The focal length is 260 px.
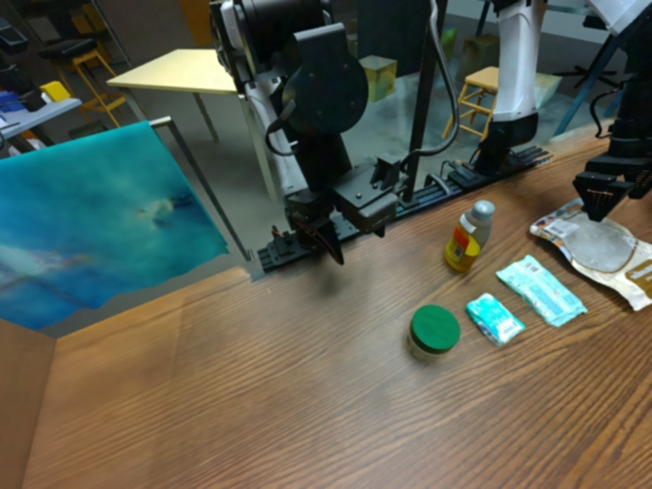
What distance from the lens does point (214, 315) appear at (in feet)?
1.693

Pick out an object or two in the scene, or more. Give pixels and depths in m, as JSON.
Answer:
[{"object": "light green packet", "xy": [559, 303], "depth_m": 0.448}, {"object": "bottle", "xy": [470, 238], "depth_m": 0.442}]

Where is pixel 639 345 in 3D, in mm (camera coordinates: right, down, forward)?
(502, 162, 410)

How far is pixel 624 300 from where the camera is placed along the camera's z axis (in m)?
0.456

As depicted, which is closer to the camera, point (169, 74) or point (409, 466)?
point (409, 466)

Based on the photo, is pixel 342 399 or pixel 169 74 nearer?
pixel 342 399

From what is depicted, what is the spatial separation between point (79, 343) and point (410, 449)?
63.0 cm

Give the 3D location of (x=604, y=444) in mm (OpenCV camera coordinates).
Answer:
(372, 266, 341)

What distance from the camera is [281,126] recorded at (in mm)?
199

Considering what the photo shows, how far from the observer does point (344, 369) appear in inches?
16.91

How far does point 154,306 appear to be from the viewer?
54.2cm

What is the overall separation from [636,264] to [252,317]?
0.711 m

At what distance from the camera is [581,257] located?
0.488 m

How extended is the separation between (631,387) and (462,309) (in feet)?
0.779

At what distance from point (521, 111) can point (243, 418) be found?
2.549 ft

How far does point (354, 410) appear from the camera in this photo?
39.2 cm

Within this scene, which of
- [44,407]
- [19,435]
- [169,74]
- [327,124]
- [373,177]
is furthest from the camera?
[169,74]

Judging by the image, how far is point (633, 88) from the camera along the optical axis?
0.365 metres
